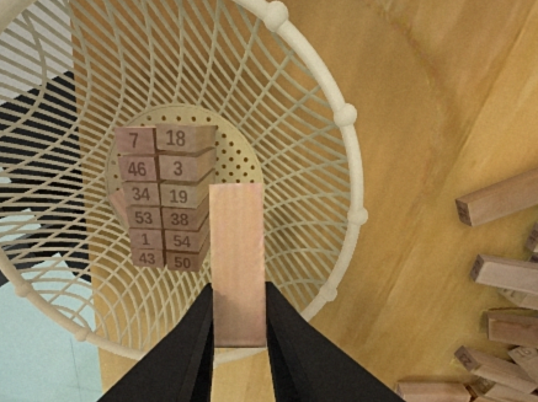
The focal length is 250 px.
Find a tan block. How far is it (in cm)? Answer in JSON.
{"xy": [239, 326], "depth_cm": 10.0}
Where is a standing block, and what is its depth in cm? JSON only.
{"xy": [179, 133], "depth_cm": 13.4}
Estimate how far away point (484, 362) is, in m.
0.242
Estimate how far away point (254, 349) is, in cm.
18.4
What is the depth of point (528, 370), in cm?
24.2
